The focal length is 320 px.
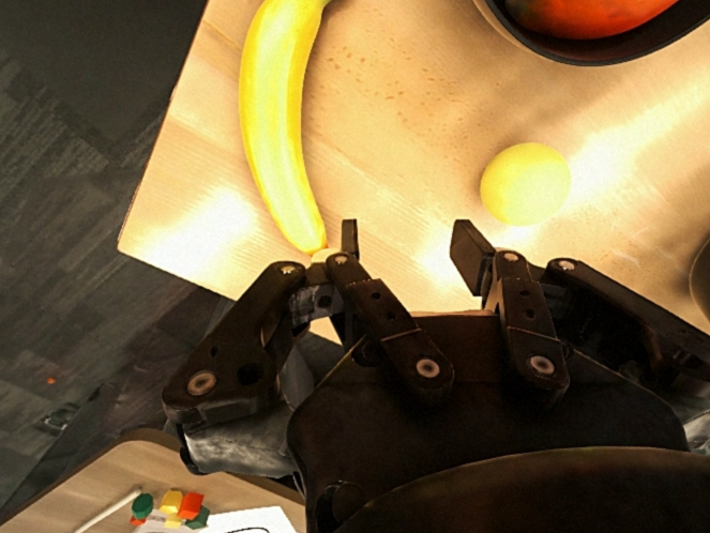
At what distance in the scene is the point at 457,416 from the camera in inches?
2.56

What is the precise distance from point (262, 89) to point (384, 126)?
0.288ft

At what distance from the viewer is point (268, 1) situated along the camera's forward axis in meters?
0.16

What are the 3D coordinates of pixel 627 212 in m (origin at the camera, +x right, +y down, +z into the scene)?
(0.244, -0.049, 0.272)

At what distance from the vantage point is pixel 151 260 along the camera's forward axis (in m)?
0.27

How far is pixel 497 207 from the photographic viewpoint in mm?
216

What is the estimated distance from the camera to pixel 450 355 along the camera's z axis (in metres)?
0.08

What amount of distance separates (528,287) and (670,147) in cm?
27.3

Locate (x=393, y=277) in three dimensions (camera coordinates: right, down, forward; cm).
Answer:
(3.7, 1.0, 29.5)

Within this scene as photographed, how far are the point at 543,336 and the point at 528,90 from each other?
216mm

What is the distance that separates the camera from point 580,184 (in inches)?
10.09

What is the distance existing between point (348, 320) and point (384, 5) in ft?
0.65

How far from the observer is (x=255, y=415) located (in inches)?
2.88

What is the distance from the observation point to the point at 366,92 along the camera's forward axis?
0.21m

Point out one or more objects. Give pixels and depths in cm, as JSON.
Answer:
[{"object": "yellow banana", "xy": [291, 209], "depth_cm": 21.9}, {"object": "yellow ball", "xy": [530, 188], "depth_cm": 19.8}]

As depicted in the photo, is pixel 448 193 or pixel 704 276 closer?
pixel 448 193

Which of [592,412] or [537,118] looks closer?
[592,412]

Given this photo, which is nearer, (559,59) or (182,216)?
(559,59)
